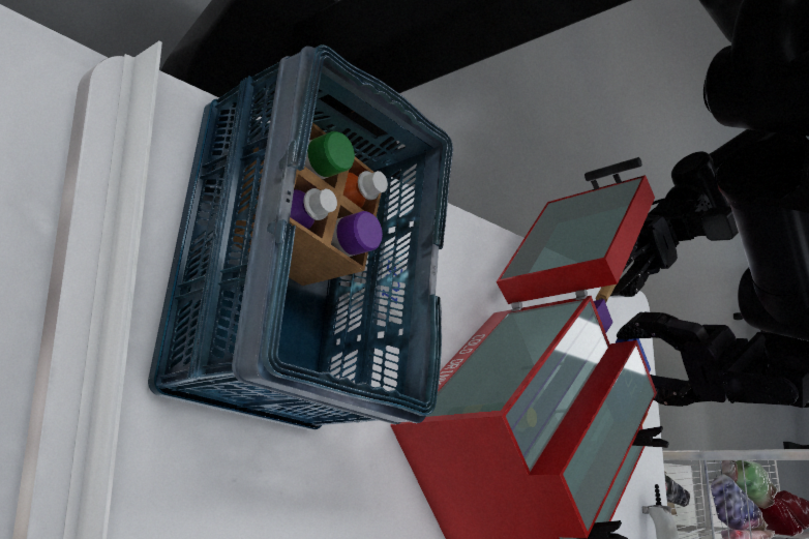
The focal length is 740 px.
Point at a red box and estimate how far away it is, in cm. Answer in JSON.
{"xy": [547, 370], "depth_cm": 87.4}
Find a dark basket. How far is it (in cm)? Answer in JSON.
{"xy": [226, 322], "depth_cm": 71.8}
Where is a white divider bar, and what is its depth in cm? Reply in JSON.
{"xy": [108, 321], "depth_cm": 61.6}
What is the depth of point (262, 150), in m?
0.654
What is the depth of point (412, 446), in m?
0.875
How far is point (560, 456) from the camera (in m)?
0.809
